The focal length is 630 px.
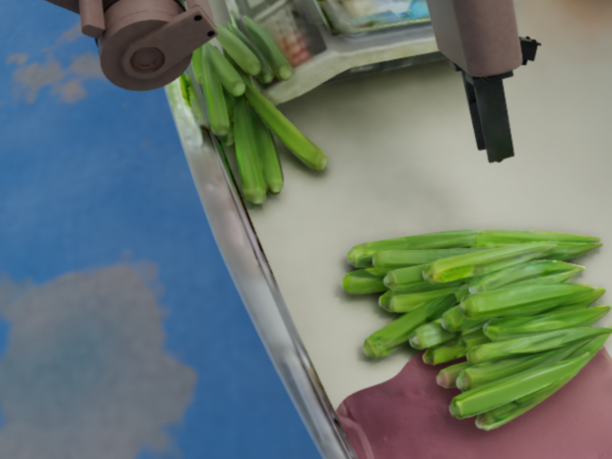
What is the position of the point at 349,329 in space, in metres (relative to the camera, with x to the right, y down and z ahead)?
(0.040, 0.096, 0.598)

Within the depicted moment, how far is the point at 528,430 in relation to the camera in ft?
1.740

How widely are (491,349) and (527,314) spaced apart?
0.052 metres

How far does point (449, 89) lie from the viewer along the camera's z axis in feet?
2.536

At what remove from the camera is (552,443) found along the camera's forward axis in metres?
0.521

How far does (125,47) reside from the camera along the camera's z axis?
0.397 meters

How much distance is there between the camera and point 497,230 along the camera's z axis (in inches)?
24.88

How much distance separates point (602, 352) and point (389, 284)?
0.737 feet

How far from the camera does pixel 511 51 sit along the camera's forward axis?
0.473 m

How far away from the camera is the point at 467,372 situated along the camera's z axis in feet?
1.683

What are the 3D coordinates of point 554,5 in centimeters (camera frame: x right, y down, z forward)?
(38.0, -34.7, 87.7)

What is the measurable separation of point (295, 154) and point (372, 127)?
0.343 feet

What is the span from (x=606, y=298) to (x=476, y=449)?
0.218 metres

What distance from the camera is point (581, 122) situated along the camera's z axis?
0.739m

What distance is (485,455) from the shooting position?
20.51 inches

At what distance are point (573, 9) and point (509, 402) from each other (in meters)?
0.661

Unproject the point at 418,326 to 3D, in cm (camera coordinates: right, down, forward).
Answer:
(10.2, 9.1, 57.3)
